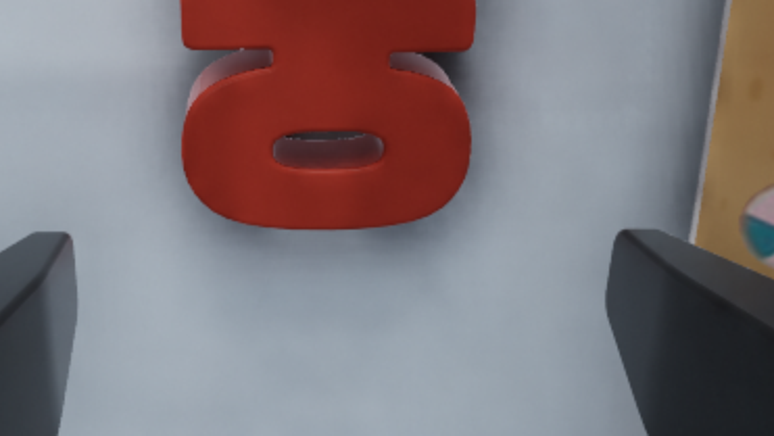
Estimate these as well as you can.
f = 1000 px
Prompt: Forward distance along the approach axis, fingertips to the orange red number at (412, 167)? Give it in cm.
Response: The gripper's remaining advance to be level with the orange red number at (412, 167) is 2.4 cm.

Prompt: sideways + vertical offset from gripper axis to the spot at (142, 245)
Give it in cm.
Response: The sideways and vertical offset from the gripper's axis to the spot at (142, 245) is 2.6 cm left and 1.6 cm down.

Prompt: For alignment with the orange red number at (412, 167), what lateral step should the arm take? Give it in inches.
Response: The lateral shift required before the jaws line up with the orange red number at (412, 167) is 0.4 in right.

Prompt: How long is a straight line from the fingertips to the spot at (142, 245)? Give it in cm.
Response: Measured at the fingertips, my distance to the spot at (142, 245) is 4.8 cm.

